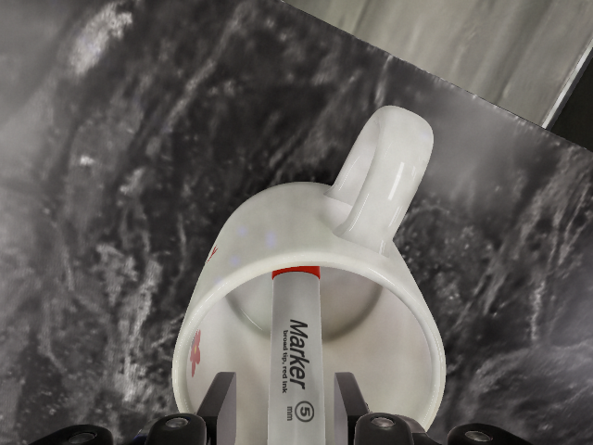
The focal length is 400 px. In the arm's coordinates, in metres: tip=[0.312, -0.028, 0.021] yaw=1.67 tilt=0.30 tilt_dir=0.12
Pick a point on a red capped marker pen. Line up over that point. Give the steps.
Red capped marker pen: at (299, 301)
Spot straight below the gripper: (286, 364)
Offset right in the picture: about 0.006 m
Offset up in the picture: about 0.017 m
Picture right, in the arm's axes = (cos(yaw), sin(yaw)) = (cos(1.67), sin(1.67)) = (-0.099, 0.995)
Picture up, in the arm's axes = (-sin(yaw), cos(yaw)) = (-0.995, -0.099)
Move = offset right * picture right + offset up * picture up = 0.006 * (-0.099, 0.995) + 0.017 * (-0.995, -0.099) = (-0.018, 0.004) m
New position = tip + move = (0.312, -0.028) + (-0.018, 0.004) = (0.294, -0.024) m
Distance to move = sqrt((-0.018)^2 + 0.004^2) = 0.018 m
Already lined up (within 0.02 m)? 0.018 < 0.02, so yes
